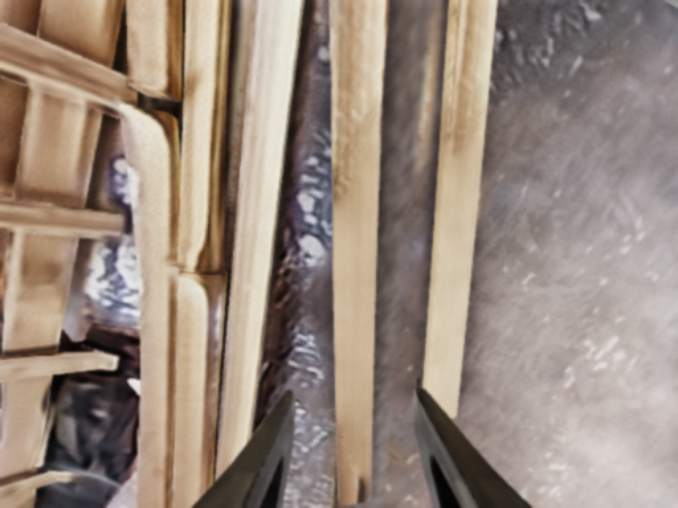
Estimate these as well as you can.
In its own frame, the gripper should go toward the strip @ (360, 57) by 0.002m to the right and 0.143m up.
The surface at (453, 344) lies to the gripper's right.
The fingertips would come level with the strip @ (360, 57) after a forward move of 0.071m.
Aligning the TCP with the surface at (411, 462) requires a shift to the right.
Measured at the fingertips, my distance to the surface at (131, 64) is 0.191m.
To face the surface at (411, 462) head-on, the arm should shift in its camera frame down.
